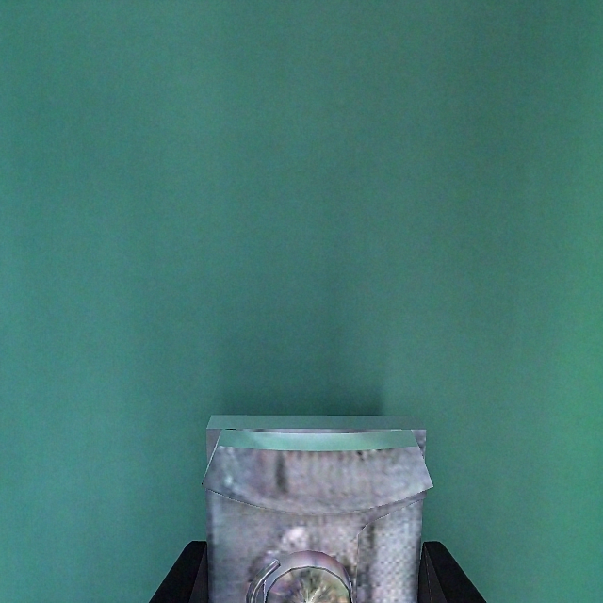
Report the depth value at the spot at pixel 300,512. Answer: Its depth is about 10.2 cm.
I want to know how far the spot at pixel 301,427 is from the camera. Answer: The depth is 10.8 cm.
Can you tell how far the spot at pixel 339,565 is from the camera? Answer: Somewhere near 10.9 cm.
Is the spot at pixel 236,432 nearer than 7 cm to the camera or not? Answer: No.
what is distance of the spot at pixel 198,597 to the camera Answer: Depth: 9.9 cm.
